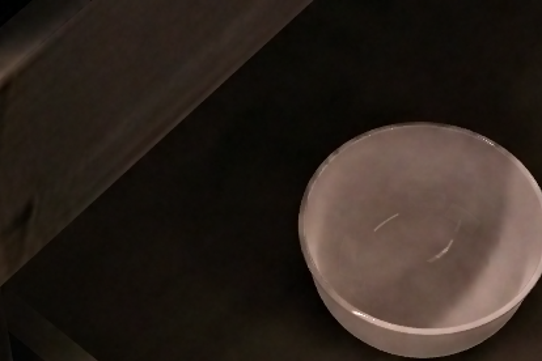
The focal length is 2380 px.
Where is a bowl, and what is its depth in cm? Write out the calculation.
Location: (440, 221)
Edge pixels: (336, 320), (506, 150)
Apparent size = √((506 - 336)² + (320 - 150)²) = 240 px
Real size ≈ 12.8 cm
Depth = focal length · real size / apparent size = 2380 · 12.8 / 240 = 126.9 cm
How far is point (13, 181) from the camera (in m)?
0.97
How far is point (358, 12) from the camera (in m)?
1.36
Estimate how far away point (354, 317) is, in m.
1.18
